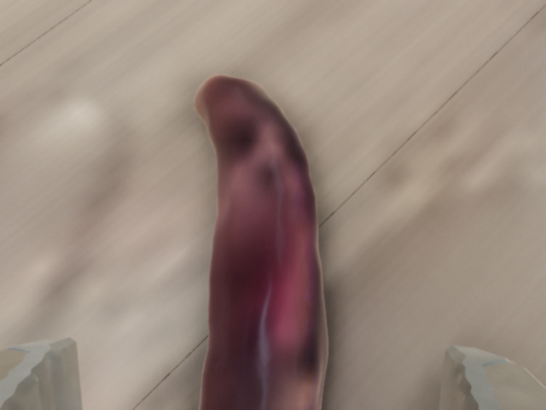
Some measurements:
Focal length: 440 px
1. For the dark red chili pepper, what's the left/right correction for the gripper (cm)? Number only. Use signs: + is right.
-0.3
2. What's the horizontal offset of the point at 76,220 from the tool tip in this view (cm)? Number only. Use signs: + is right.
-7.3
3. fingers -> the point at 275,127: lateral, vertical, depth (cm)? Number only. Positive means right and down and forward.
0.4, -6.0, 5.7
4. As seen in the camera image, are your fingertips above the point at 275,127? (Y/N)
N.
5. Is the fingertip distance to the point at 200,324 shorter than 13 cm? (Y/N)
Y.
